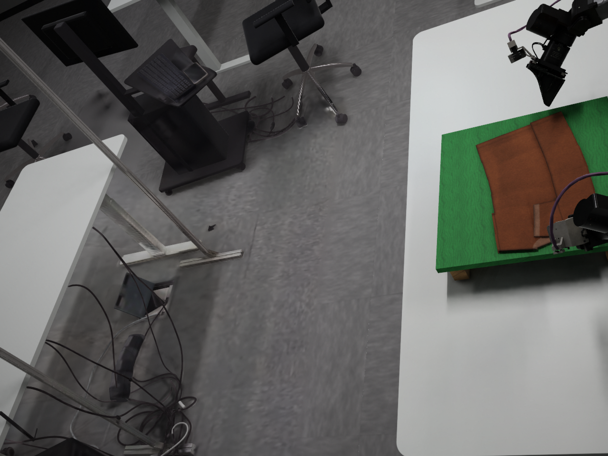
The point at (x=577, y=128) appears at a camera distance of 5.6 feet.
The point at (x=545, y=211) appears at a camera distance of 5.2 feet.
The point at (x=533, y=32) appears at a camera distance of 5.5 feet.
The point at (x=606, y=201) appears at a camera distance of 4.1 feet.
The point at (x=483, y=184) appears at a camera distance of 5.7 feet.
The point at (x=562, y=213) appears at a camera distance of 5.1 feet.
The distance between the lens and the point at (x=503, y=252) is 5.2 feet.
